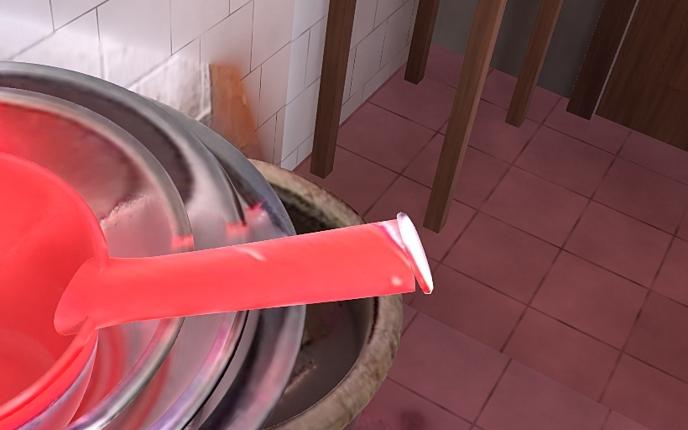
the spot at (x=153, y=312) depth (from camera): 427 mm
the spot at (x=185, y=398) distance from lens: 437 mm
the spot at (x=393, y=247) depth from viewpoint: 409 mm
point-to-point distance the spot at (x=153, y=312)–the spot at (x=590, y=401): 1352 mm
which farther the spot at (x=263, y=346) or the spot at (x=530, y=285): the spot at (x=530, y=285)
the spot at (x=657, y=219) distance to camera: 2025 mm
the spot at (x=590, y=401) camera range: 1627 mm
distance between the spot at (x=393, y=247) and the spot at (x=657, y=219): 1759 mm
